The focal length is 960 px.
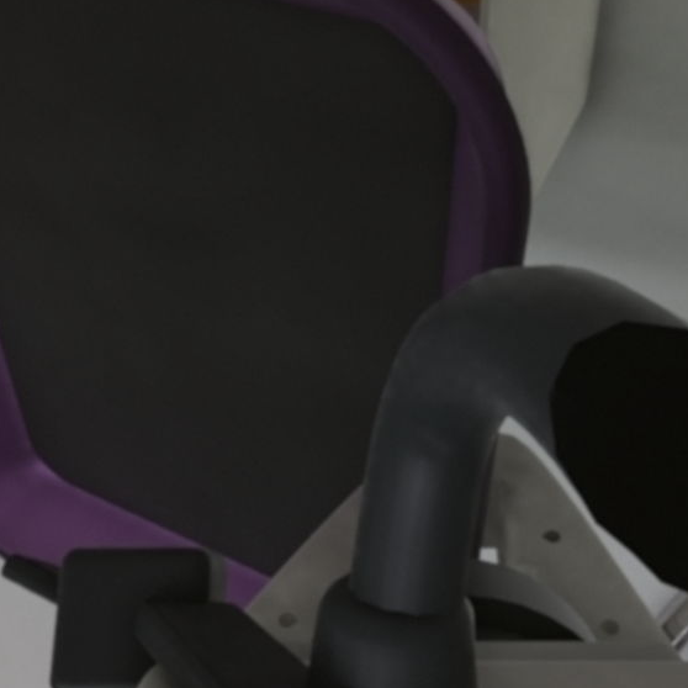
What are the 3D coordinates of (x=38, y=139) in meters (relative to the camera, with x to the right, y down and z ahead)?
(-0.034, -0.023, 0.107)

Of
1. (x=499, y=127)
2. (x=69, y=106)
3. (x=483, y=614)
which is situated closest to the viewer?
(x=483, y=614)

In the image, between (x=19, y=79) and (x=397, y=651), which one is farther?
(x=19, y=79)

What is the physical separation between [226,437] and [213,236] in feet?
0.108

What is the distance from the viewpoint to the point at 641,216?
247 millimetres

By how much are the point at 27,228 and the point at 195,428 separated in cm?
3.3

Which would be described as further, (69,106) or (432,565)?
(69,106)

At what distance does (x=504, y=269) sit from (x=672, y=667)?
0.067 ft

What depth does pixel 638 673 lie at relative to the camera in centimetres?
3.5

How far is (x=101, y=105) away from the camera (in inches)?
3.90

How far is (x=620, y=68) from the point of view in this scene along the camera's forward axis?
23.0 centimetres

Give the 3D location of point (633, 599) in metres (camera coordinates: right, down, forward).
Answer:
(0.025, 0.022, 0.085)

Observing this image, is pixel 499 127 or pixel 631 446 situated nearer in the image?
pixel 631 446

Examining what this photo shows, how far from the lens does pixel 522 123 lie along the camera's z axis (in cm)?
16.4

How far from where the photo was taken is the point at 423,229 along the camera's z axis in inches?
3.50

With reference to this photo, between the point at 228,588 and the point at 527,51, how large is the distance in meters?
0.097

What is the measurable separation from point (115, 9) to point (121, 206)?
0.024 metres

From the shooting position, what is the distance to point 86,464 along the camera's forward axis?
0.149 meters

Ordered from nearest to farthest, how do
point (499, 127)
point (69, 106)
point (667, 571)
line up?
point (667, 571)
point (499, 127)
point (69, 106)

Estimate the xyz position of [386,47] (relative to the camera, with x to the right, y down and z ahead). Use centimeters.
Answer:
(0.4, -2.5, 7.8)

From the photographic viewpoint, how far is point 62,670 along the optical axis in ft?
0.125

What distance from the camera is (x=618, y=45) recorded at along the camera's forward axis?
8.93 inches

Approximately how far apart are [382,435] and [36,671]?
52.9 centimetres
